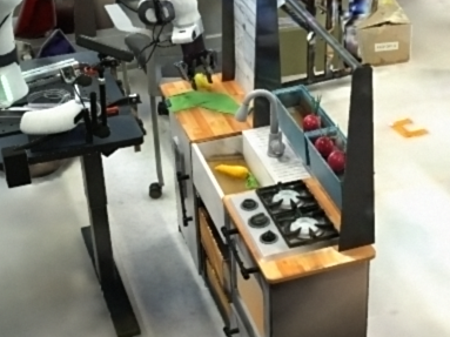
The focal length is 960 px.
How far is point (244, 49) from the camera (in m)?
3.10
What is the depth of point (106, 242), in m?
3.08
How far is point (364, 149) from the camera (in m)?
2.32
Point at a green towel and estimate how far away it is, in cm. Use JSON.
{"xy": [222, 102], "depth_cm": 310.8}
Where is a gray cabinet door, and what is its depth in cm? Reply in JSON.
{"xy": [187, 203], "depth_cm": 316.4}
